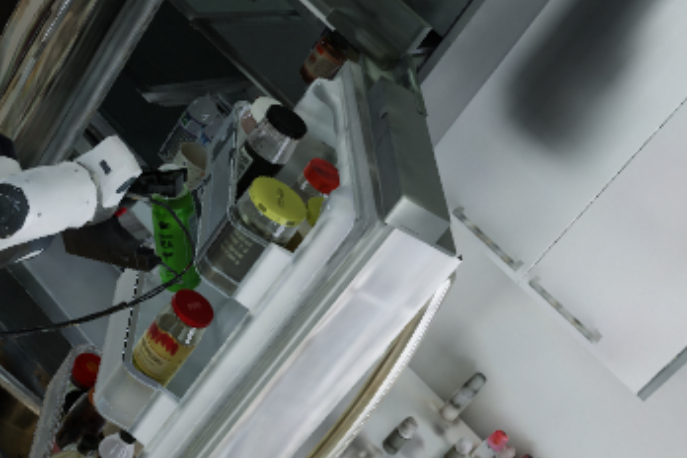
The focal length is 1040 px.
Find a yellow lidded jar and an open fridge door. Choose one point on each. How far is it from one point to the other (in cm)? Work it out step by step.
Yellow lidded jar: pixel (241, 214), depth ≈ 131.7 cm
Open fridge door: pixel (381, 194), depth ≈ 126.4 cm
Offset in the image plane ≈ 17.6 cm
Depth offset = 131.7 − 126.4 = 5.3 cm
Total distance = √(offset in the image plane² + depth offset²) = √(17.6² + 5.3²) = 18.4 cm
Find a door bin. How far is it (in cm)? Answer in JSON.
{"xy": [249, 269], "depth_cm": 131.8}
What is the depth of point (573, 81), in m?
1.936
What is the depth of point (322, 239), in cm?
127.1
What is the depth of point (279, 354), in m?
1.320
